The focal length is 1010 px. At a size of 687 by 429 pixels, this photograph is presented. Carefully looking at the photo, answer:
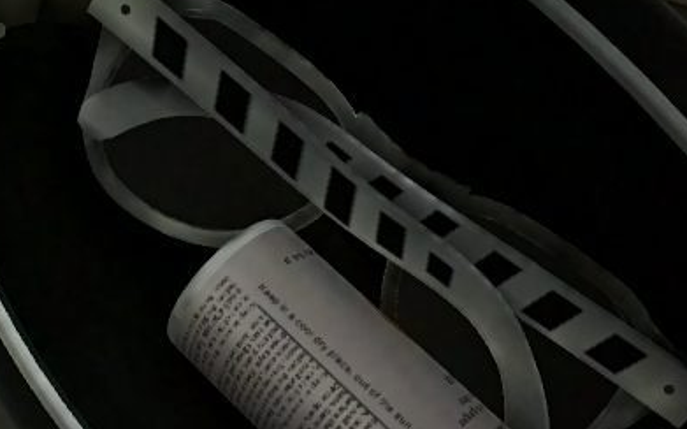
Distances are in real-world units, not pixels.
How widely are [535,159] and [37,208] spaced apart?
9.1 centimetres

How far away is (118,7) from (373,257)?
0.222 feet

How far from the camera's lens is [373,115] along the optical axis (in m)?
0.199

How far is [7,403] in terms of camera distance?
0.453 feet

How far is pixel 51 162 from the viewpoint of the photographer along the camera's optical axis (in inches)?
7.38

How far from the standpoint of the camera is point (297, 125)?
0.543 ft

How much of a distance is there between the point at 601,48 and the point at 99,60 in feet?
0.311

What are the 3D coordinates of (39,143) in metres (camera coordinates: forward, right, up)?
(0.185, -0.057, 0.013)

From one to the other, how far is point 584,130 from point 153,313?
0.279 ft

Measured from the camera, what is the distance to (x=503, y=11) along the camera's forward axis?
0.171 metres

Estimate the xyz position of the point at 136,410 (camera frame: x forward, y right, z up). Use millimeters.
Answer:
(173, -37, -34)

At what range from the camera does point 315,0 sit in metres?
0.193

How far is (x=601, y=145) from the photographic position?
174mm

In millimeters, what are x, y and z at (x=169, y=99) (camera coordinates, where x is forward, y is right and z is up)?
(175, -30, 20)

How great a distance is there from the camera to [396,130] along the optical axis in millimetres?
198

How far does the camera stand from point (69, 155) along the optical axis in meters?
0.192
